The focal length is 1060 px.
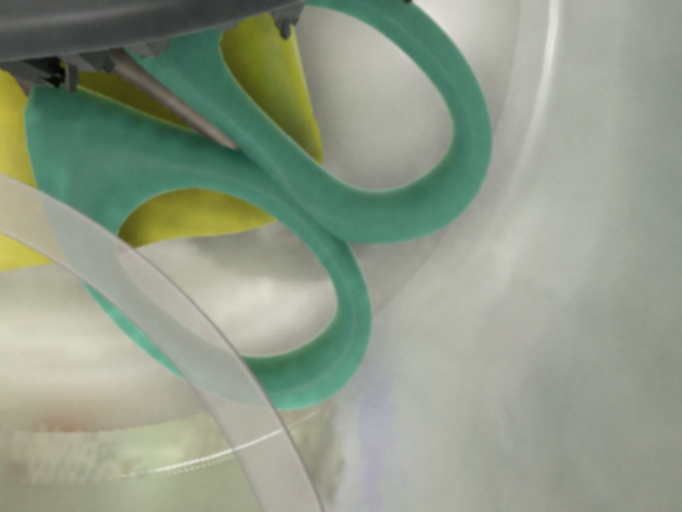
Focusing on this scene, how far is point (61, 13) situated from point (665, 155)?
79mm

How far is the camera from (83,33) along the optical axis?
3.77 inches

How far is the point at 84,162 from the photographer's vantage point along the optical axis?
13.8cm

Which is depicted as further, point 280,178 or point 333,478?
point 333,478

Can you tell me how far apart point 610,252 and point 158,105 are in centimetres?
6.5

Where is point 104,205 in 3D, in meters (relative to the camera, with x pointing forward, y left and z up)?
(0.141, 0.032, 0.007)

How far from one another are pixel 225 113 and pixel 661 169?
0.057 m

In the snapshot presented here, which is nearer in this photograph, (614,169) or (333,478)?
(614,169)

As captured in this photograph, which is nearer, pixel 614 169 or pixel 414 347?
pixel 614 169

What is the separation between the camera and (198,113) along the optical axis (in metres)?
0.139

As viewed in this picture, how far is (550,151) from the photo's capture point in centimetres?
15.6

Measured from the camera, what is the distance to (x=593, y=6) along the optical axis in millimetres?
145

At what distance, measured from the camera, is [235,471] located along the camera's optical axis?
17.5cm

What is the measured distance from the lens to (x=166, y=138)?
13.9 cm

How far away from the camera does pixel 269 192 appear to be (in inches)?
5.56

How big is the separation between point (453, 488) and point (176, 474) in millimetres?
50

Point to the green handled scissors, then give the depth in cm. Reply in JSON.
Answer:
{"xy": [70, 157], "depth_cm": 13.8}

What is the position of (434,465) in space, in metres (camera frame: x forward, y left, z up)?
(0.158, -0.014, -0.031)
